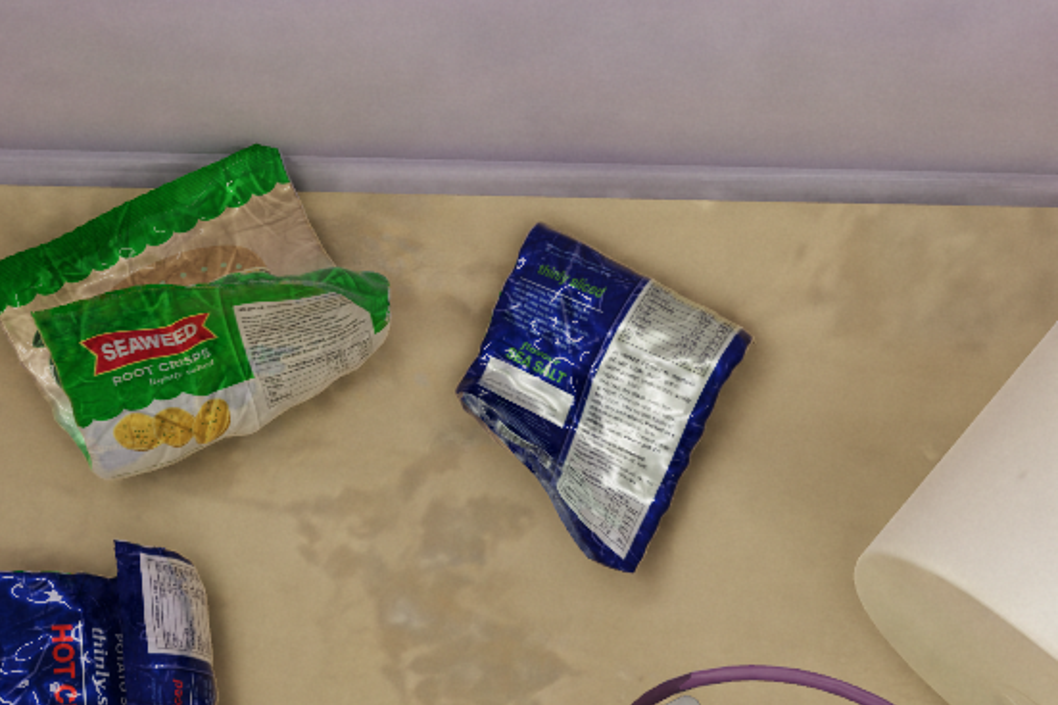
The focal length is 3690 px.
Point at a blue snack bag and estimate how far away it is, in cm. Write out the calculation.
Location: (613, 371)
Edge pixels: (480, 344), (690, 454)
Size in pixels = sqrt((690 - 480)**2 + (454 - 344)**2) = 237 px
Actual size ~ 13.0 cm
Distance from the camera = focal length * actual size / size in pixels = 3690 * 13.0 / 237 = 202.4 cm
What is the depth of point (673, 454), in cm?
197.6
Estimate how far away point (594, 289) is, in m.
1.992
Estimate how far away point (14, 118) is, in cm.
201.0
